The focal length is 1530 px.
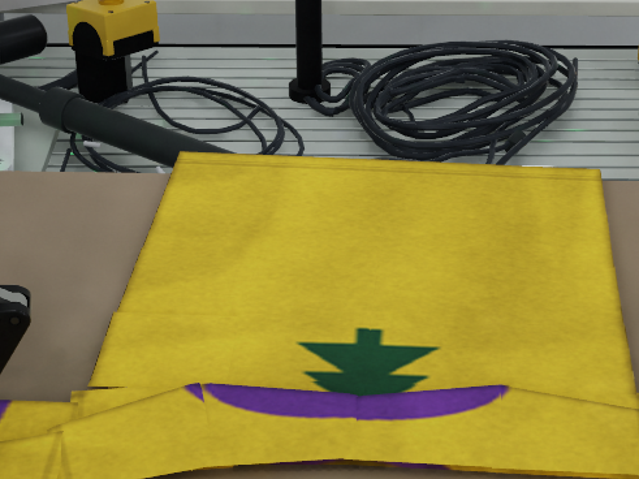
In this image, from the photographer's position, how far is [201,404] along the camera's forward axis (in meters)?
0.90

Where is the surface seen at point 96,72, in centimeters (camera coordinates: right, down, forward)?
(-22.6, -17.0, 156.8)

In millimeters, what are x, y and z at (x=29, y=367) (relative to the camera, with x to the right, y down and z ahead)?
(-179, 79, 949)

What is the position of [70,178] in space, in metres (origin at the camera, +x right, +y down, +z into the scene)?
(-0.187, -0.046, 1.164)

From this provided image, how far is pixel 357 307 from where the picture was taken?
99.5 centimetres

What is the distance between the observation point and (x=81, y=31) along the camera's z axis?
5.025 feet

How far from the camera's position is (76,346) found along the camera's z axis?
0.97 m

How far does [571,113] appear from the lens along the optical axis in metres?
1.56

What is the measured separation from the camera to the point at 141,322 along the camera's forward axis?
98.3cm

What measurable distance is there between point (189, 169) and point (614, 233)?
0.32 metres

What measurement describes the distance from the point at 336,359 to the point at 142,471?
0.509 feet

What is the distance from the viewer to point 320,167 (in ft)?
3.83

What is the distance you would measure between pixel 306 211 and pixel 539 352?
0.23 meters

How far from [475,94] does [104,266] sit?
647 millimetres

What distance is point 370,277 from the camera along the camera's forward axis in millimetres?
1027

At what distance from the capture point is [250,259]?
1049 mm
